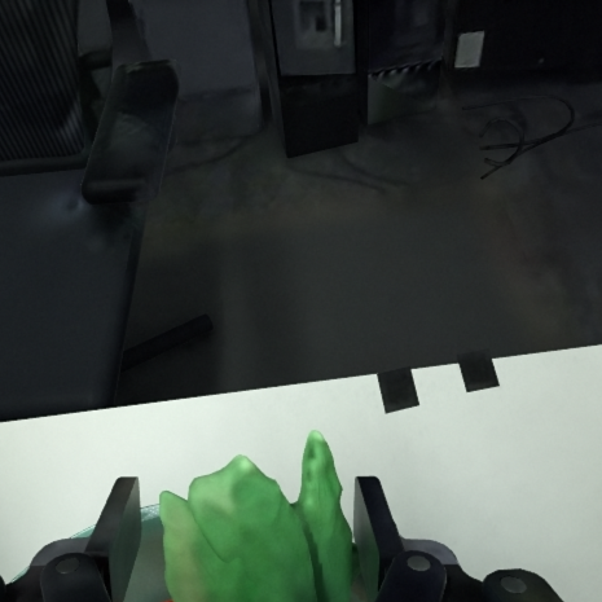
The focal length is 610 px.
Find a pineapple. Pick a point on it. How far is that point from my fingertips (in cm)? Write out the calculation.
Where the fingertips would meet: pixel (248, 494), depth ~ 18.5 cm
Pineapple: pixel (236, 546), depth ~ 15.0 cm
Ahead = object depth - fingertip depth = 15.0 - 18.5 = -3.5 cm
Right of the fingertips ~ -0.2 cm
Down from the fingertips ~ 0.2 cm
Distance = sqrt(ahead**2 + right**2 + down**2) = sqrt((-3.5)**2 + (-0.2)**2 + 0.2**2) = 3.5 cm
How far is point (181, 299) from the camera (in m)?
1.388
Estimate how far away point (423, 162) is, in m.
1.554
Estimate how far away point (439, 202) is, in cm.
146.2
